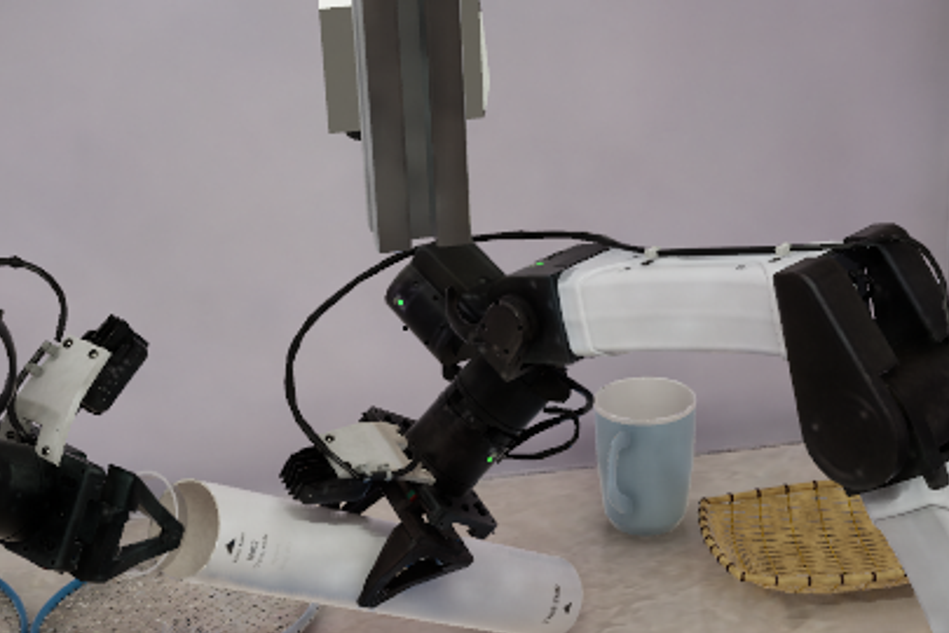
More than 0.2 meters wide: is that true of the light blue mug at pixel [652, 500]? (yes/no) no
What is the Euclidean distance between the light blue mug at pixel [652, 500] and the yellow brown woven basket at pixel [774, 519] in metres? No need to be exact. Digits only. 0.1
